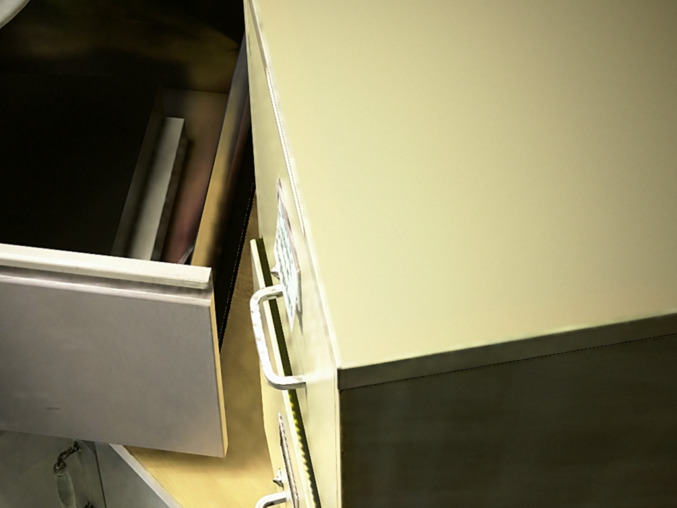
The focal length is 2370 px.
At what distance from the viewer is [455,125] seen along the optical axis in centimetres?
163.9

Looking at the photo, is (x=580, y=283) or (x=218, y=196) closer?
(x=580, y=283)

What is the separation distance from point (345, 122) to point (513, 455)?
0.260 metres

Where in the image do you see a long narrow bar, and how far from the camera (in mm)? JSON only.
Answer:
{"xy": [149, 221], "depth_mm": 2426}

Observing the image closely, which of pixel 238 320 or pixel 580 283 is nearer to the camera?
pixel 580 283

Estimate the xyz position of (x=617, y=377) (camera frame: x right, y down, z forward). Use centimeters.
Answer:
(18.8, 8.3, 159.6)

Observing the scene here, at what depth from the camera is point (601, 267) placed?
1.567 meters

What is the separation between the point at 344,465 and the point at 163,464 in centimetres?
78.2

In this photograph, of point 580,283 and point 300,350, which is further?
point 300,350

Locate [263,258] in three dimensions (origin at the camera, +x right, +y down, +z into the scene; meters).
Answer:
(-0.063, 0.004, 1.996)

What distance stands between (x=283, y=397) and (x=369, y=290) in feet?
1.228

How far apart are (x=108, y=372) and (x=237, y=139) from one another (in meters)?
0.327

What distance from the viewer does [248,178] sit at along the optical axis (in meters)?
2.469

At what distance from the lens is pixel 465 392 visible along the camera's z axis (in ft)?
5.164

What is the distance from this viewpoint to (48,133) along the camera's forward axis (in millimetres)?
2444

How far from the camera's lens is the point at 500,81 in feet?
5.451

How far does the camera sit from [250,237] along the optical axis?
254.3cm

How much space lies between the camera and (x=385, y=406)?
156.9 centimetres
